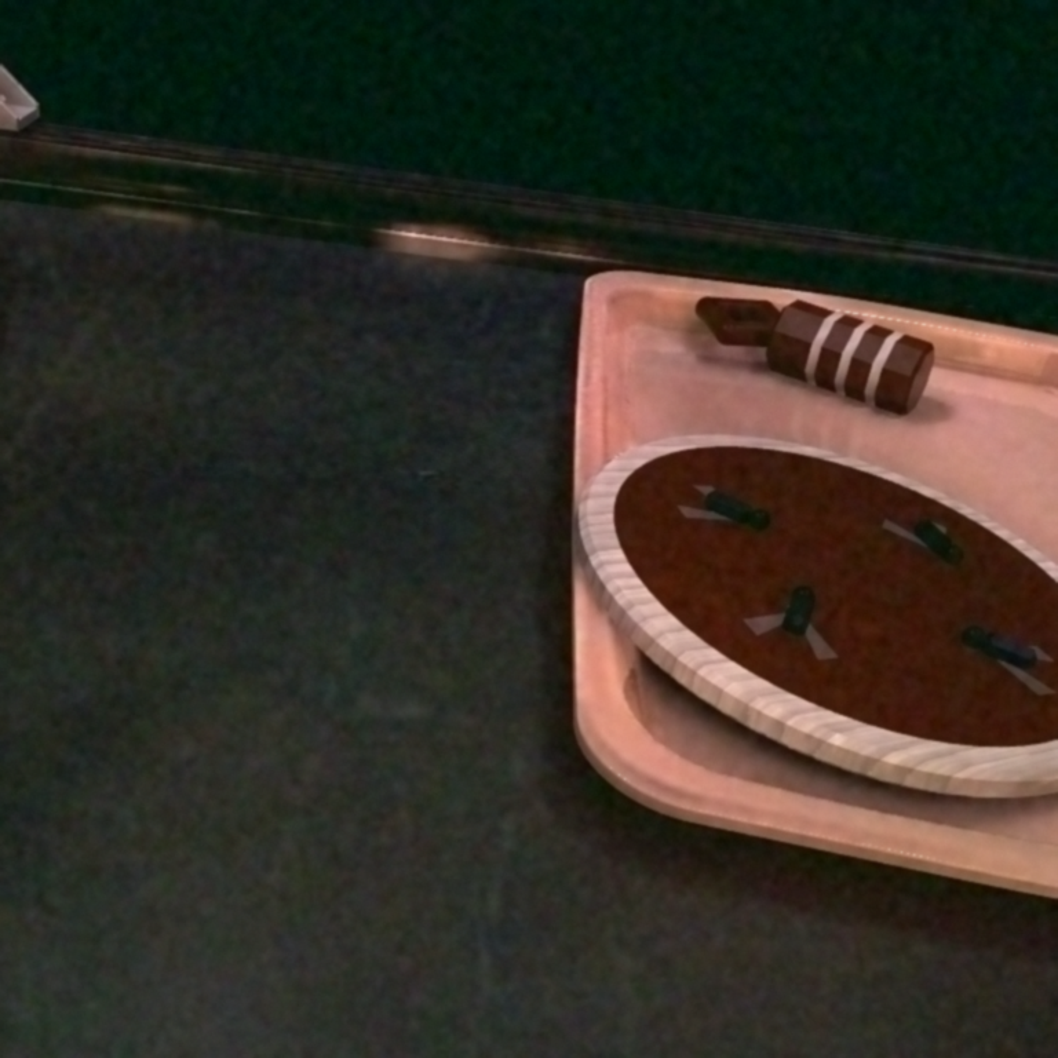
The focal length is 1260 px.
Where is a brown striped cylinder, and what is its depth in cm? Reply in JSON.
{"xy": [891, 386], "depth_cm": 30.6}
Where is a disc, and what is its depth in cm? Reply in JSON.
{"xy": [681, 542], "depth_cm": 21.7}
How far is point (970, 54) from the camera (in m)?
0.372
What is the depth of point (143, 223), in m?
0.366
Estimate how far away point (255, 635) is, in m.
0.205
